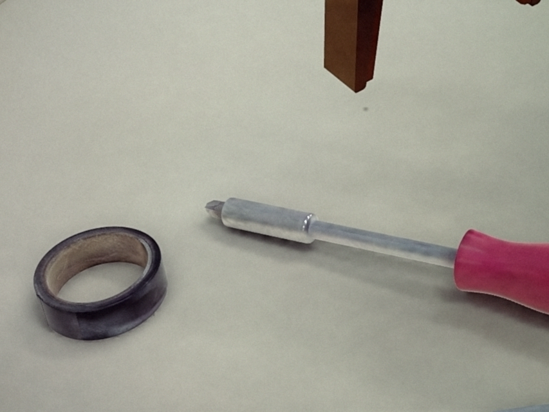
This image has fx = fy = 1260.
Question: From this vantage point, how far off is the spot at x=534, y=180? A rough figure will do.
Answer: About 43 cm.

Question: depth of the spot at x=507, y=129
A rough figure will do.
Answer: Estimated at 46 cm.

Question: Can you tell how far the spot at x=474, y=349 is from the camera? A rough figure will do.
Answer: Its depth is about 37 cm.

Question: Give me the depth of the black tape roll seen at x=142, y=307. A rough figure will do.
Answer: It's roughly 40 cm from the lens.

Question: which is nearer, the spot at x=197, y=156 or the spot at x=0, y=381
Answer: The spot at x=0, y=381.

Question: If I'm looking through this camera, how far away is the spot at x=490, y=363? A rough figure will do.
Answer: It's about 36 cm away.

